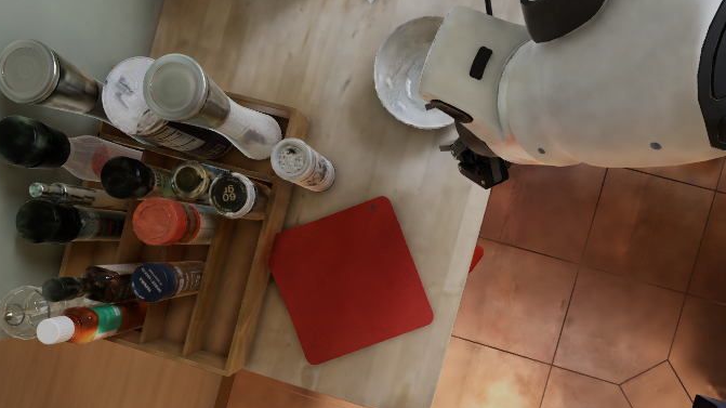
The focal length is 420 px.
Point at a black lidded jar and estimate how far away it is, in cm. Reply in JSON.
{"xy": [44, 229], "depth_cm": 47.0}
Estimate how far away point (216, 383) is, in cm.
154.4
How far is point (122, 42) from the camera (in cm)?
57.8
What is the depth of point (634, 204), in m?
1.432
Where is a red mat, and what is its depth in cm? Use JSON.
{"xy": [346, 302], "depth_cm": 58.1}
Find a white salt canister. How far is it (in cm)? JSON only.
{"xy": [289, 161], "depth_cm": 48.4}
